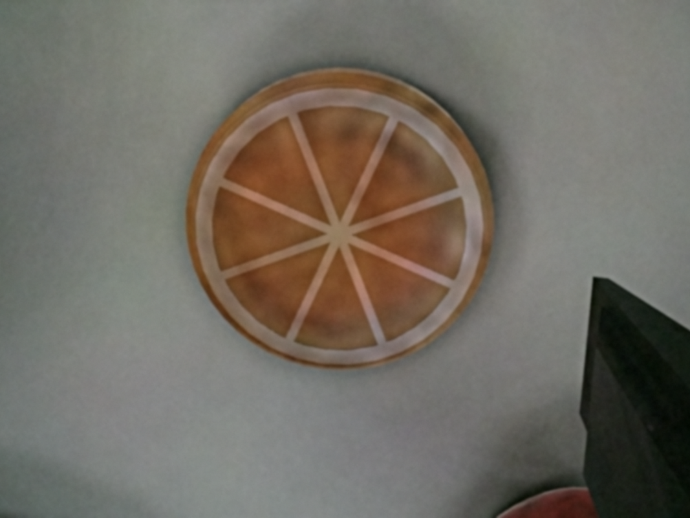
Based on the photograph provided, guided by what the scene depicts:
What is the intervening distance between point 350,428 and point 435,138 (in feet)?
0.241

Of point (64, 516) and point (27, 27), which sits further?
point (64, 516)

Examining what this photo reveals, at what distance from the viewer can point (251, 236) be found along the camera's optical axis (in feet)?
0.467

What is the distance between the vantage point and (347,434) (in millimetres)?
178

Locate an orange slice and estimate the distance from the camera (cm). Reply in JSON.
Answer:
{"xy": [293, 188], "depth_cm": 13.9}

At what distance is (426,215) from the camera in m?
0.140

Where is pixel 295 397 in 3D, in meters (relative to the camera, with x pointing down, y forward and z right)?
(0.031, 0.175, -0.011)

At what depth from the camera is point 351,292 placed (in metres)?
0.145

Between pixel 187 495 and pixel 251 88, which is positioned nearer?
pixel 251 88

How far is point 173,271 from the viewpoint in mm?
166

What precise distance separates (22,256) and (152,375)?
3.7 centimetres

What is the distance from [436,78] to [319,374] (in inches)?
2.67

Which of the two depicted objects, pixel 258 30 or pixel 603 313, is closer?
pixel 603 313

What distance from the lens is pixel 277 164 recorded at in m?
0.138

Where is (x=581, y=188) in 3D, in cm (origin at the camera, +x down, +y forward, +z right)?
(-1.4, 15.9, 4.8)

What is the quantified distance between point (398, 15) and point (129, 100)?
0.179ft

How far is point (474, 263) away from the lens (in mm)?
143

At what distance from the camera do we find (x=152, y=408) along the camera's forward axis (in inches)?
6.96
